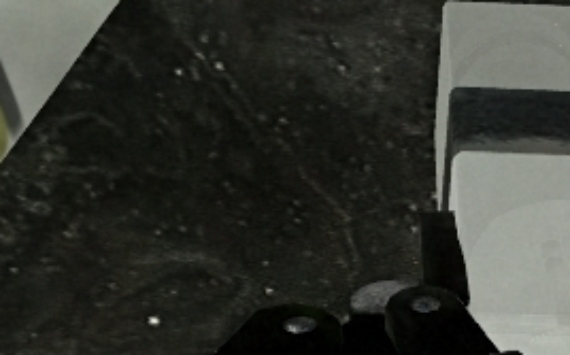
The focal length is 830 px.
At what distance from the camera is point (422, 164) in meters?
0.28

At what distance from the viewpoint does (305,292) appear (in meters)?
0.32

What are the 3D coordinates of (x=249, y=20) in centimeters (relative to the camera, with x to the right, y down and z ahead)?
(-1.0, -4.7, 26.6)

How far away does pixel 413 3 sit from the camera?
25.6 cm

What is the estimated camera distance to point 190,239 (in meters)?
0.31

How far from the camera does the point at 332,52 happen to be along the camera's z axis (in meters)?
0.27

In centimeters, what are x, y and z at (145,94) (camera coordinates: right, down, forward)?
(-4.4, -2.6, 28.3)

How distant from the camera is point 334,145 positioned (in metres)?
0.28

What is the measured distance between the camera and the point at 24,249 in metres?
0.32

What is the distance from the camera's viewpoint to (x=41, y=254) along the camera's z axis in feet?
1.05

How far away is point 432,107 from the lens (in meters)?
0.27
